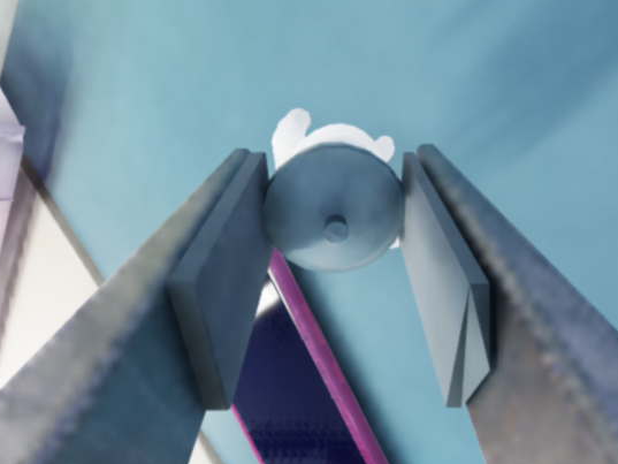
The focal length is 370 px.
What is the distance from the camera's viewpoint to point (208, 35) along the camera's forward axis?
167 millimetres

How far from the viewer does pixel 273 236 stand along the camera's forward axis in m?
0.075

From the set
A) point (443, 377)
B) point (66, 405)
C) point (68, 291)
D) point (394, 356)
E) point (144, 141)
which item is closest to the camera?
point (66, 405)

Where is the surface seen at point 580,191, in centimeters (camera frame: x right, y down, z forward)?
(8.6, -1.3, 11.0)

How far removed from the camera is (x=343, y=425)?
0.175 metres

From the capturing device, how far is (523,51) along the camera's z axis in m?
0.108

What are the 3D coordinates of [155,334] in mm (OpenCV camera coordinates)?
(-15, 10, 36)

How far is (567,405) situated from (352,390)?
0.554 feet

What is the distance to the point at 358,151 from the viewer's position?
65 mm

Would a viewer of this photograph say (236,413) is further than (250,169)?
Yes

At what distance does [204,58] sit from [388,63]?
91mm

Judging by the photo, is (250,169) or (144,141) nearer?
(250,169)

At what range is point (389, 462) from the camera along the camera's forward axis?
181 mm

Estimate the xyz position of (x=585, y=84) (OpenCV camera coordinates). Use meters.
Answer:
(0.082, -0.044, 0.102)

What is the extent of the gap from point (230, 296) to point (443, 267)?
2.8cm

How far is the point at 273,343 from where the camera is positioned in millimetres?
184

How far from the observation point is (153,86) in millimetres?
193

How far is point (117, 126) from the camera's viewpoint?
217 millimetres

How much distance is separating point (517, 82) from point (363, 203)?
8.2 centimetres

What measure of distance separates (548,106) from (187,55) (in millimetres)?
156

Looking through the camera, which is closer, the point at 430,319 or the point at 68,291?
the point at 430,319

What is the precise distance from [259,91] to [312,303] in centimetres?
10.1

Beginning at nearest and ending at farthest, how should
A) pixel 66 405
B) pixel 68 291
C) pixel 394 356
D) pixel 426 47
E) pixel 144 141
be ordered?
pixel 66 405 < pixel 426 47 < pixel 394 356 < pixel 144 141 < pixel 68 291
